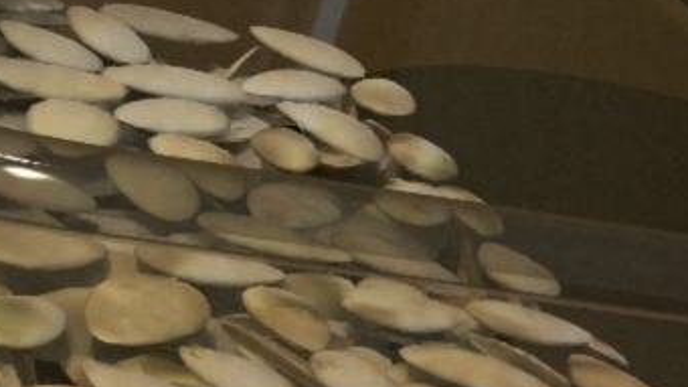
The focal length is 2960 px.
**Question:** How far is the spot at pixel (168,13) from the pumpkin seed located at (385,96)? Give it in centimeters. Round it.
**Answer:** 3 centimetres

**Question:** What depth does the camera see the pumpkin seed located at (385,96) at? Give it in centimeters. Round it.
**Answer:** 39 centimetres

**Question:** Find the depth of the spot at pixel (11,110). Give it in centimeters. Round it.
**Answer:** 37 centimetres

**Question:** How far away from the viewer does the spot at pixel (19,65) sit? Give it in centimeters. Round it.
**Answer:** 36 centimetres

